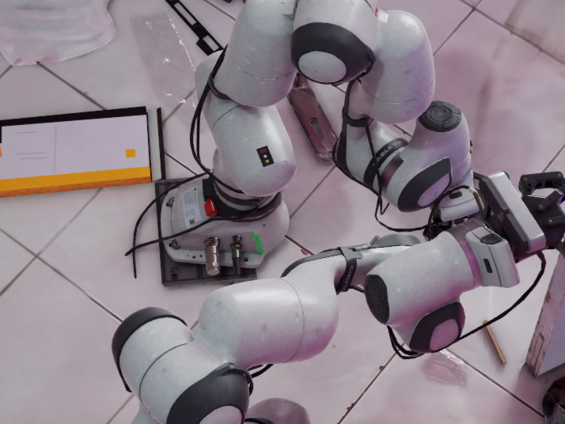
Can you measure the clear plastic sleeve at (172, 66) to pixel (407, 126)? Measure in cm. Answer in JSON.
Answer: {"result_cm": 45}
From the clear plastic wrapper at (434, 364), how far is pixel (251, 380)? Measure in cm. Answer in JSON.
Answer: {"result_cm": 81}
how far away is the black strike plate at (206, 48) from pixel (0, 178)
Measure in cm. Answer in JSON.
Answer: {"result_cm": 46}
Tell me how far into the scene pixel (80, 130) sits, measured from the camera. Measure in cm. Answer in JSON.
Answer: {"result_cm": 304}
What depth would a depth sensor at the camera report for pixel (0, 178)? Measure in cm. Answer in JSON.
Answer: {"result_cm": 300}
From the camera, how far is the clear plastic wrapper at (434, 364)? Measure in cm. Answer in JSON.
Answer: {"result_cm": 285}
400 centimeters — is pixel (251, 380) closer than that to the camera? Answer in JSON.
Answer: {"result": true}
